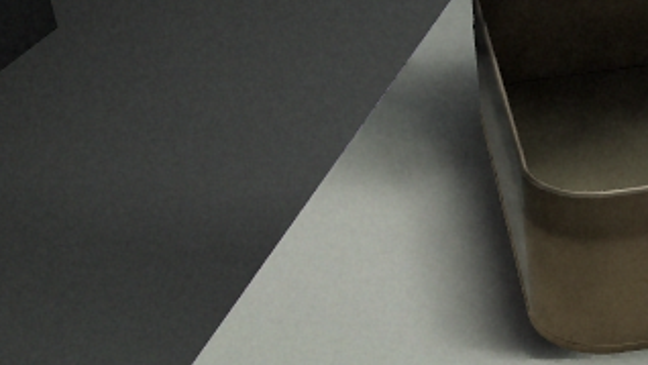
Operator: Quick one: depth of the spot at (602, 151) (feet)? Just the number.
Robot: 1.5
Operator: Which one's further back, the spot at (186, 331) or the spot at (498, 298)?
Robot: spot at (186, 331)
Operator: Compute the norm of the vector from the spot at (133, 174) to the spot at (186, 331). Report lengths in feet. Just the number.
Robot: 1.6
